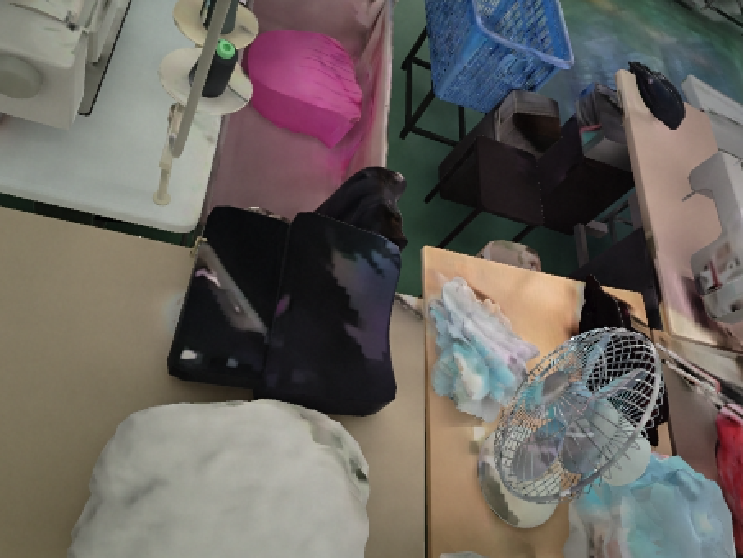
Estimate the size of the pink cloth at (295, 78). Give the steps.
Actual size ≈ 34.5 cm
Edges: (247, 58), (362, 106)
Apparent size = √((362 − 247)² + (106 − 58)²) = 125 px
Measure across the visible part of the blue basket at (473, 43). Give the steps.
Actual size ≈ 55.6 cm
Edges: (428, 43), (567, 30)
Apparent size = √((567 − 428)² + (43 − 30)²) = 140 px
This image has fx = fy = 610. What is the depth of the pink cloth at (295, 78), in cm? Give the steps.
Depth = focal length × actual size / apparent size = 610 × 34.5 / 125 = 168.4 cm
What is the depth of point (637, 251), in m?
2.163
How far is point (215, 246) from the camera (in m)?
1.144
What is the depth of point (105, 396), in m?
1.036
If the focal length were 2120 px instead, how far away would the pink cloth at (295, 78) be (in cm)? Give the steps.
Depth = focal length × actual size / apparent size = 2120 × 34.5 / 125 = 585.1 cm
